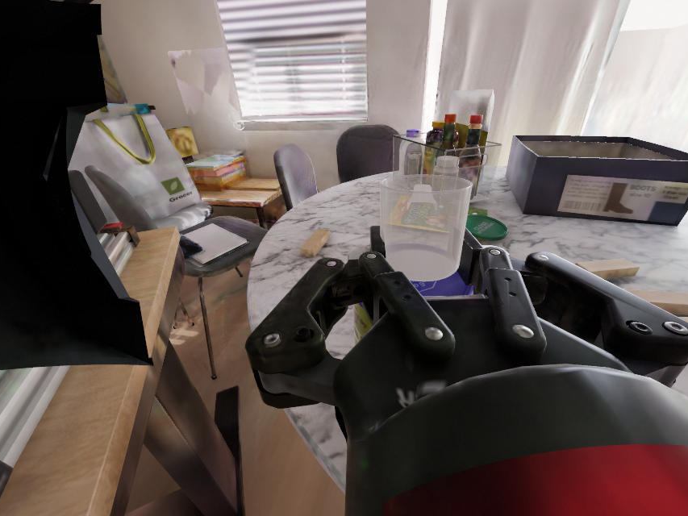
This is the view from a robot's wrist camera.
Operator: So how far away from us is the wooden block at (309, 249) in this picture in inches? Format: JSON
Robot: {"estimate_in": 17.9}
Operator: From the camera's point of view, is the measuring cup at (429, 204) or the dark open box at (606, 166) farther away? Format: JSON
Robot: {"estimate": "dark open box"}
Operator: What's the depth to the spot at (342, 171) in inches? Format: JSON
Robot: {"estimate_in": 69.9}
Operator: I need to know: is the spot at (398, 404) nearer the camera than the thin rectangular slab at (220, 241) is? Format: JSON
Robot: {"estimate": true}
